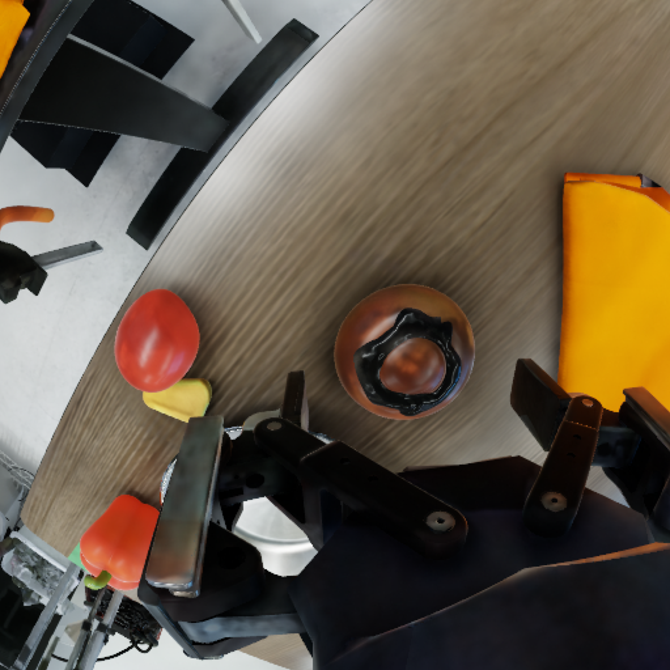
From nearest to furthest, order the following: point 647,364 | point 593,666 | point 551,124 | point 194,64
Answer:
point 593,666
point 551,124
point 647,364
point 194,64

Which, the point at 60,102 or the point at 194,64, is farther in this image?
the point at 194,64

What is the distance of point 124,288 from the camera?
0.899m

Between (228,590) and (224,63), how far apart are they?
948 millimetres

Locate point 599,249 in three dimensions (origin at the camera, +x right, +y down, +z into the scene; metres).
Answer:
(0.129, -0.042, 0.164)

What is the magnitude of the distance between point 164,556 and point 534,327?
7.67 inches

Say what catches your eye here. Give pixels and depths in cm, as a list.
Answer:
- clamp (11,275): 23.1 cm
- red tomato (156,322): 15.6 cm

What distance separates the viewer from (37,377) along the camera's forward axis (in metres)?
0.986

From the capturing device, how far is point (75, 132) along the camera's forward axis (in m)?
0.600

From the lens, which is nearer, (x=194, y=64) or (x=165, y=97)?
(x=165, y=97)

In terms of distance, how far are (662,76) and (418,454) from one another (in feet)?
0.879

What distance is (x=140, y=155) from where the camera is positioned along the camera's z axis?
0.788 meters

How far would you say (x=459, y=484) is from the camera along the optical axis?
0.292 feet

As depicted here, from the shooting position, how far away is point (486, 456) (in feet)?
0.730

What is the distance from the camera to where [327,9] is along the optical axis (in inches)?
26.89

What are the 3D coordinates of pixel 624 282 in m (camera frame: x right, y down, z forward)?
(0.149, -0.028, 0.170)

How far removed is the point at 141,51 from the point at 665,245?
0.846 m

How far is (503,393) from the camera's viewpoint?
0.207 m
